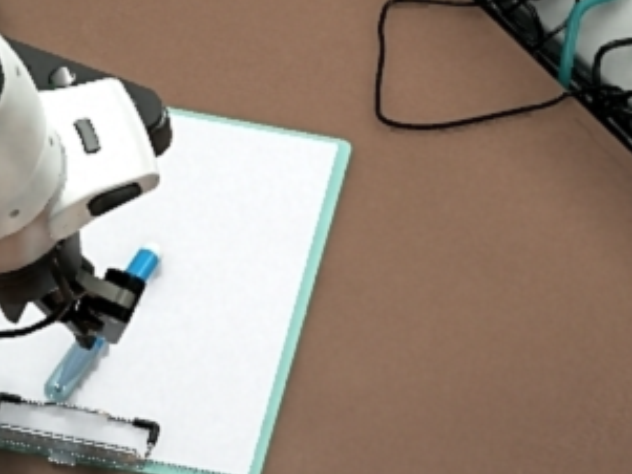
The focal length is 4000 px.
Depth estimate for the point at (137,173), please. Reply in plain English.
From the viewpoint of this photo, the point at (137,173) is 2.11 m away.

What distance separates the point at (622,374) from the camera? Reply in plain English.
Looking through the camera, the point at (622,374) is about 2.41 m away.

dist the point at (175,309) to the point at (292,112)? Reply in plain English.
The actual distance between the point at (175,309) and the point at (292,112) is close to 0.20 m.

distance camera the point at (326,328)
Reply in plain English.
The distance between the lens and the point at (326,328) is 2.42 m.

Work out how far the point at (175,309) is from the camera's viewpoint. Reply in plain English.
The distance between the lens and the point at (175,309) is 2.41 m.

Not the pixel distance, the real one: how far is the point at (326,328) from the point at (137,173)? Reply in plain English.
In the real scene, the point at (326,328) and the point at (137,173) are separated by 0.34 m, point to point.

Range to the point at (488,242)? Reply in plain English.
The depth of the point at (488,242) is 2.48 m.

